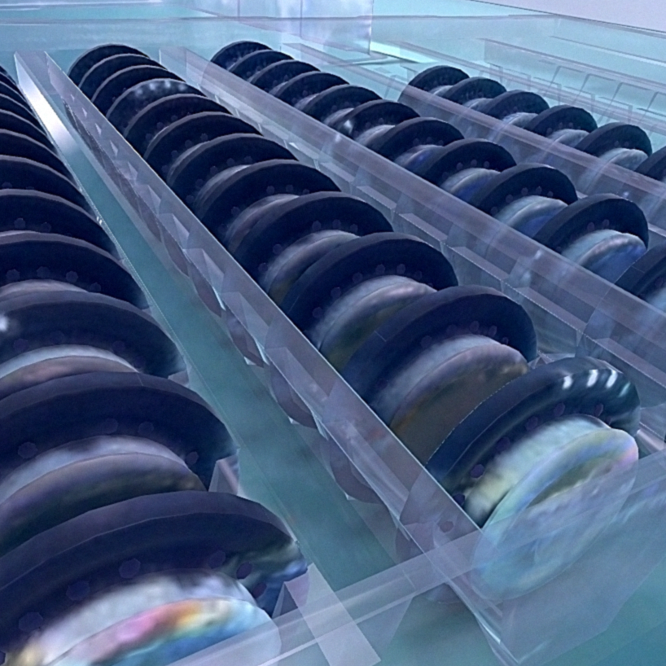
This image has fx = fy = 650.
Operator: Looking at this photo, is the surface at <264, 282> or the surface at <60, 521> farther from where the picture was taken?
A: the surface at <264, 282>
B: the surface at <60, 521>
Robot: A
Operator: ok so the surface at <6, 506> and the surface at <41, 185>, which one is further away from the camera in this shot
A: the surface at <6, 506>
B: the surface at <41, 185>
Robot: B
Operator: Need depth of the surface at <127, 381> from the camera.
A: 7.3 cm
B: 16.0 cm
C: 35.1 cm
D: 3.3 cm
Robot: A
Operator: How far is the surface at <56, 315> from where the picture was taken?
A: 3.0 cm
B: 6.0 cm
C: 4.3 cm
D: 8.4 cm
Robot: D
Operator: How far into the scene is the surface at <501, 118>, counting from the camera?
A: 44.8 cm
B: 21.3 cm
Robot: B
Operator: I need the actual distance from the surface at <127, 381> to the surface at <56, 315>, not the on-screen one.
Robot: 1.9 cm
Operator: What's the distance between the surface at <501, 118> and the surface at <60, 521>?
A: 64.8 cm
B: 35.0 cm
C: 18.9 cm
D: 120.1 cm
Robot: C
